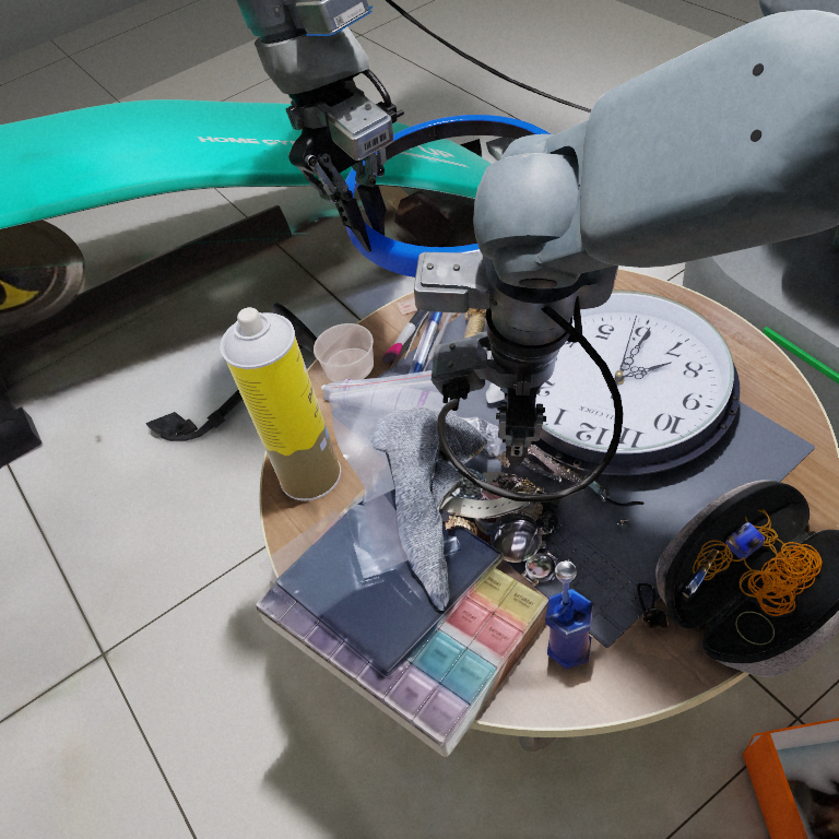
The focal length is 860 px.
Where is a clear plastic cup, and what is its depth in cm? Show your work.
Pixel: (356, 356)
Endpoints: (314, 355), (372, 349)
Size in pixels = sqrt((372 - 314)^2 + (355 - 349)^2) = 58 px
Actual size: about 6.8 cm
Depth = focal length * actual size / size in pixels = 860 * 6.8 / 58 = 100.8 cm
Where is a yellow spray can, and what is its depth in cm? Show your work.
Pixel: (298, 468)
Endpoints: (251, 417), (313, 389)
Size in pixels = sqrt((313 - 251)^2 + (417 - 389)^2) = 68 px
Actual size: about 6.2 cm
Depth = focal length * actual size / size in pixels = 860 * 6.2 / 68 = 78.4 cm
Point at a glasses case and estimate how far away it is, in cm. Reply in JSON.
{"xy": [790, 521], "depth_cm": 77.6}
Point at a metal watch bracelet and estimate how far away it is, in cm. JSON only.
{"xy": [564, 473], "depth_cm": 83.7}
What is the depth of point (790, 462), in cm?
82.9
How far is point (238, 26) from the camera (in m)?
2.334
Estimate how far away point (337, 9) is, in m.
0.647
